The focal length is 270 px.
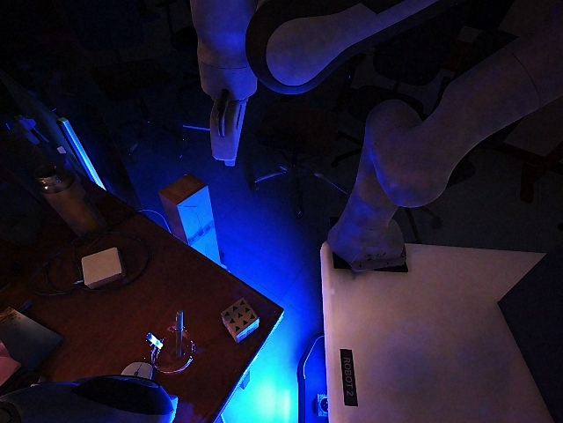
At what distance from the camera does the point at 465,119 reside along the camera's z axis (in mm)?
423

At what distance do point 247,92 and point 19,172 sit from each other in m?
0.824

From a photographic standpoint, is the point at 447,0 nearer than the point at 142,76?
Yes

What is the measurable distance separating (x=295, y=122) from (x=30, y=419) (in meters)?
1.608

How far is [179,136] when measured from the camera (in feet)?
6.823

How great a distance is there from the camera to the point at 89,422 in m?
0.261

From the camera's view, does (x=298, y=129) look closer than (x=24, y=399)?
No

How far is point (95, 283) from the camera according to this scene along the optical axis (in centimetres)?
61.4

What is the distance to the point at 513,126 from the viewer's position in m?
1.330

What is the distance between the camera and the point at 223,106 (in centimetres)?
37.1

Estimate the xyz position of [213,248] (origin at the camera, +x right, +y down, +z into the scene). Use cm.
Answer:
(-26.7, 14.7, 106.3)

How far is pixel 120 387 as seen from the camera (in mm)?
295

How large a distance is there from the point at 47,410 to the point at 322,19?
1.506 ft

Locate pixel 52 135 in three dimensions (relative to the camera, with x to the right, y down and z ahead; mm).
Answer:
(-815, -271, 963)

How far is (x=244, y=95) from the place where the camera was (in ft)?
1.355

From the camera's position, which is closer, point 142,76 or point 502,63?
point 502,63

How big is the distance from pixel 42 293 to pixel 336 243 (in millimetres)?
703
